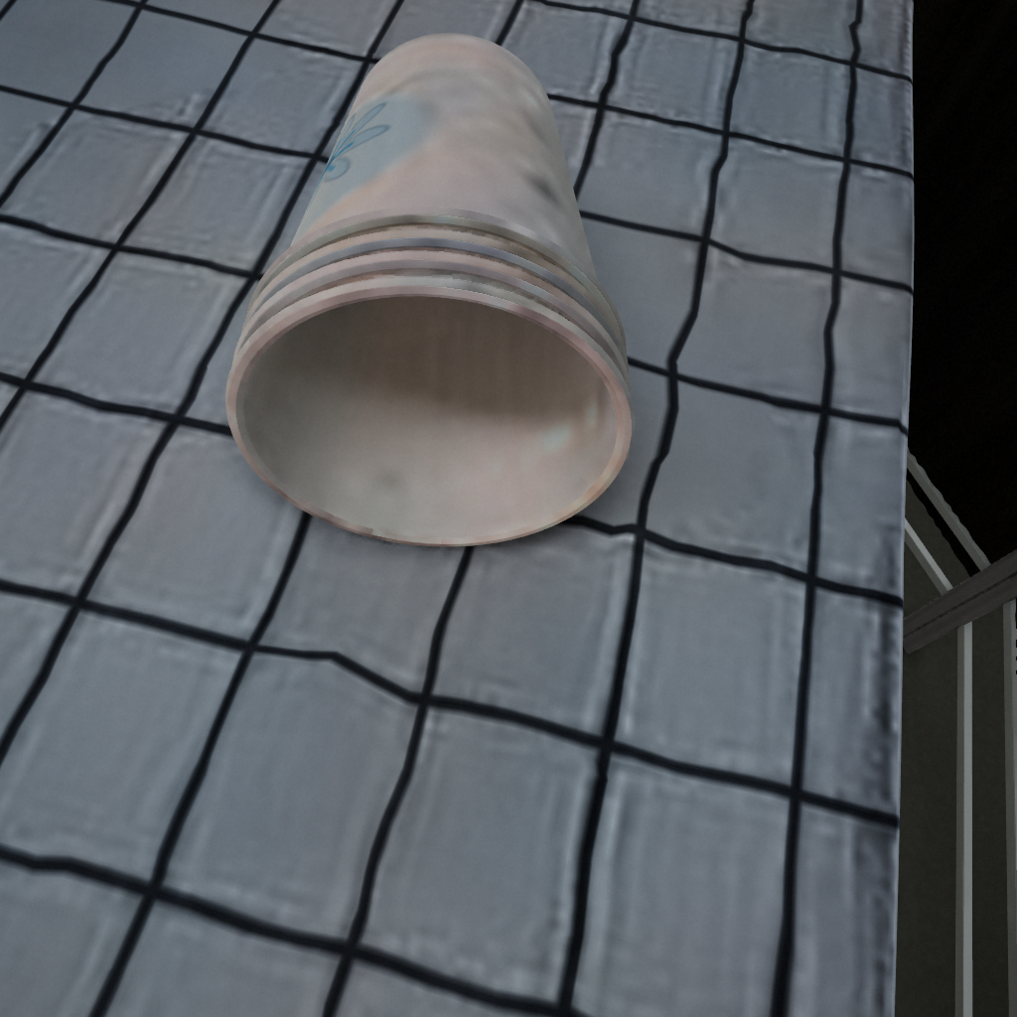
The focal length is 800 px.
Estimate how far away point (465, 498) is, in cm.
17.8
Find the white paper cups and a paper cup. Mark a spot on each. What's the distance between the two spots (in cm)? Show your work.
White paper cups: at (393, 159), depth ≈ 14.2 cm
Paper cup: at (350, 394), depth ≈ 17.9 cm
Offset across the image ≈ 4.0 cm
Depth offset = 17.9 − 14.2 = 3.7 cm
Distance = √(offset across the image² + depth offset²) = √(4.0² + 3.7²) = 5.4 cm
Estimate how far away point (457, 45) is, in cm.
17.5
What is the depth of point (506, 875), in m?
0.149
